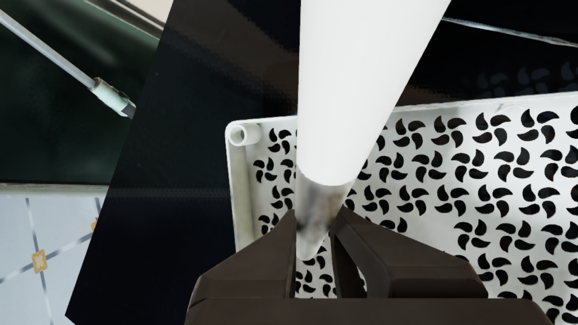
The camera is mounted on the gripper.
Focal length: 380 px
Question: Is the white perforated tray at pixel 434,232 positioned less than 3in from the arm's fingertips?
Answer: No.

